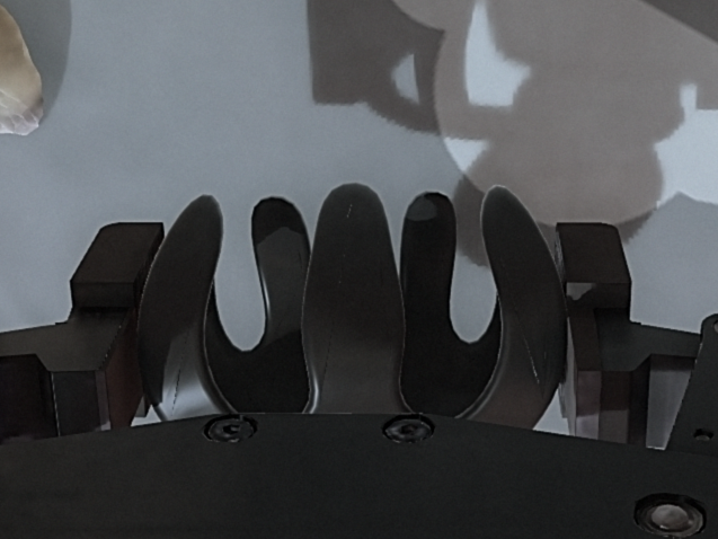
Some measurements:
what is distance of the spot at (357, 451) to the camera
Give it in centimetres. -> Depth: 12.8 centimeters.
What's the distance from my viewpoint to the spot at (556, 255)? Give it in centimetres. -> Roughly 18.0 centimeters.
Compared with the spot at (130, 458), is the spot at (256, 385) farther from the camera? Write 1 for yes and 0 for no. -> 1
Taking the spot at (393, 506) as the closer one, how much farther is the spot at (430, 373)? Give it in centimetres. -> by 7.0 centimeters
how far is it the spot at (256, 385) to the spot at (556, 255)
Give it in centimetres. -> approx 4.3 centimeters
Depth reading at the spot at (158, 452)? Give it in centimetres. -> I'd say 12.9 centimeters.
